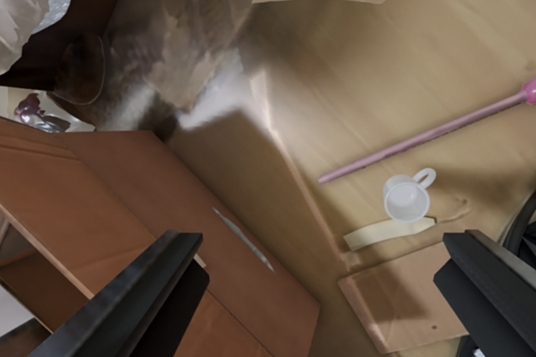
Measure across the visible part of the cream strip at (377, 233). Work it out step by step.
Real size ≈ 8.6 cm
Edge pixels: (346, 242), (431, 218)
Apparent size = √((431 − 346)² + (242 − 218)²) = 88 px
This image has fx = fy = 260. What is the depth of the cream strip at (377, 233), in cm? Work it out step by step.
Depth = focal length × real size / apparent size = 260 × 8.6 / 88 = 25.4 cm
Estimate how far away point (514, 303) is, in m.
0.06
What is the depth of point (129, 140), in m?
0.26
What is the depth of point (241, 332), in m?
0.20
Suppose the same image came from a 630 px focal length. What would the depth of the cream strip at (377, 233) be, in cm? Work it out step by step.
Depth = focal length × real size / apparent size = 630 × 8.6 / 88 = 61.6 cm
